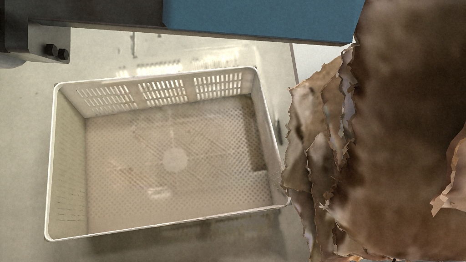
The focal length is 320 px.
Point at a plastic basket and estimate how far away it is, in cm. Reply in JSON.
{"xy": [144, 185], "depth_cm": 98.9}
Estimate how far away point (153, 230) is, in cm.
94.9
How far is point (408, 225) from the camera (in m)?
0.118
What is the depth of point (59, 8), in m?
0.086
